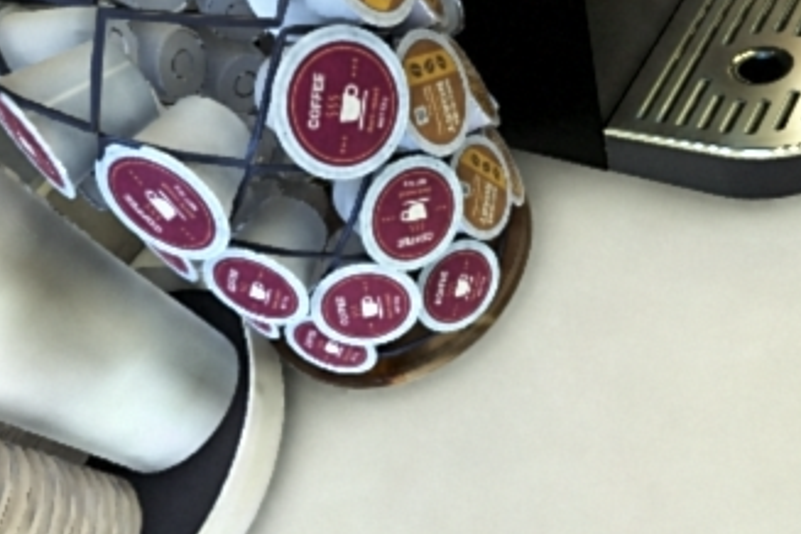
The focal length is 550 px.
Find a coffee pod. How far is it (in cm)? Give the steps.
Position in the image: (346, 86)
Edges: (317, 176), (362, 29)
Size in the image = sqrt((362 - 317)^2 + (176 - 29)^2) = 154 px
True size: about 5.0 cm
Distance = focal length * true size / size in the image = 550 * 5.0 / 154 = 17.9 cm
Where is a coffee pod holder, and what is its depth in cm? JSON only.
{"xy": [55, 69], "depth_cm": 18.6}
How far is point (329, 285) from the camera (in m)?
0.242
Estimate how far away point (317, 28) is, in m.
0.177
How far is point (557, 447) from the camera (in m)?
0.271
